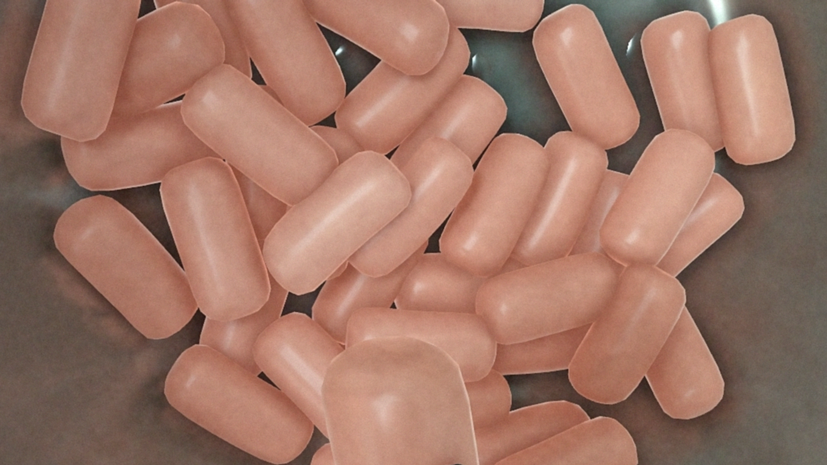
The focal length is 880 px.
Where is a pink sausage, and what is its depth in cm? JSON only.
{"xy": [754, 65], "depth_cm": 23.0}
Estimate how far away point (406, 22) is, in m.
0.207
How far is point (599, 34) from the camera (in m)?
0.231
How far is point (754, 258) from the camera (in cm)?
25.0
